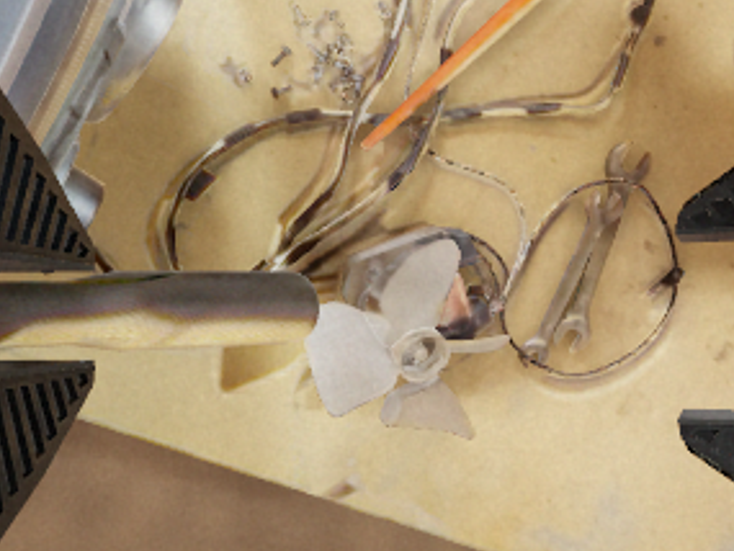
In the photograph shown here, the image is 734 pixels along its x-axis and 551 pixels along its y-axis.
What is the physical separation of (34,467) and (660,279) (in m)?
0.561

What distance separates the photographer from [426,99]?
612 millimetres

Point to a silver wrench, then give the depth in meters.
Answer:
(593, 274), 0.685 meters

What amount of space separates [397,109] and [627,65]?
0.130 meters

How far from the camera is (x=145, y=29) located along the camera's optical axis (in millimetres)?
383

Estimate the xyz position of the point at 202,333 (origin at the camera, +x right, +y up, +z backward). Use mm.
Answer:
(-31, -11, -229)

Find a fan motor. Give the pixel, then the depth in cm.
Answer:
(359,364), 58.1 cm

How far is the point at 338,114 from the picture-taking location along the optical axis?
1.996ft

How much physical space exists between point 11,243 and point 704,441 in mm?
134

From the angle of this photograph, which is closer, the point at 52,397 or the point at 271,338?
the point at 52,397

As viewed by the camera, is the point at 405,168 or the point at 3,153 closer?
the point at 3,153

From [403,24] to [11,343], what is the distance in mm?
422

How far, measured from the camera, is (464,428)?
0.602 meters

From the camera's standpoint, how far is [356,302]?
24.72 inches

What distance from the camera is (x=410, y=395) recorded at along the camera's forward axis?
0.605 m

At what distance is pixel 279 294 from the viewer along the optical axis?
0.785ft

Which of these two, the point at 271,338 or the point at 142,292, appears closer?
the point at 142,292

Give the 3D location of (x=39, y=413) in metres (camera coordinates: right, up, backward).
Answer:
(-0.049, -0.021, -0.186)

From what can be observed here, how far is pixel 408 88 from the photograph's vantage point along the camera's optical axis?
619 mm
